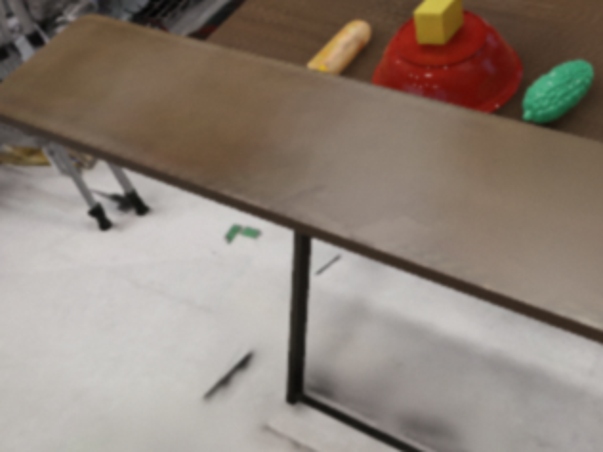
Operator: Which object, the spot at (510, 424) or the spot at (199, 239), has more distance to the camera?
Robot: The spot at (199, 239).
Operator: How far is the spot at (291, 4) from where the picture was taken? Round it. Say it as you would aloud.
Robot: Three feet.
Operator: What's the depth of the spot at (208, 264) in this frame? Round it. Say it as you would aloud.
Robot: Five feet.
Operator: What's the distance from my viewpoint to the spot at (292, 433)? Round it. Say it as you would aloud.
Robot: Four feet.
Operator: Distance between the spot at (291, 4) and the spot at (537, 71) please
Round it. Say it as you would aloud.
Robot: One foot.
